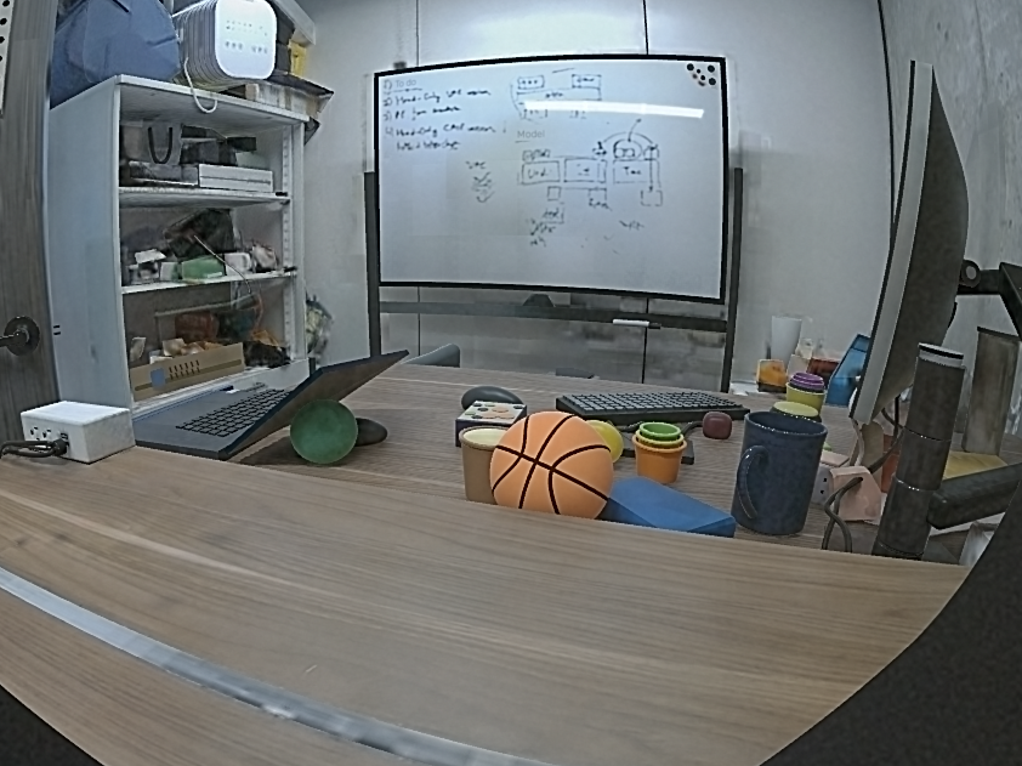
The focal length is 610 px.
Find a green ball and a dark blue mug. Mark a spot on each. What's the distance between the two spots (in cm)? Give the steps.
Green ball: at (311, 430), depth: about 69.3 cm
Dark blue mug: at (765, 477), depth: about 50.5 cm
Offset across the image: about 44.6 cm
Depth offset = 69.3 - 50.5 = 18.8 cm
Straight-line distance = sqrt(offset across the image^2 + depth offset^2) = sqrt(44.6^2 + 18.8^2) = 48.4 cm
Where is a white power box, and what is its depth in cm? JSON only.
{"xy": [101, 423], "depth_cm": 60.0}
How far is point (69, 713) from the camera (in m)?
0.25
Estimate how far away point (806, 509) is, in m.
0.51
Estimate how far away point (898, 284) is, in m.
0.46
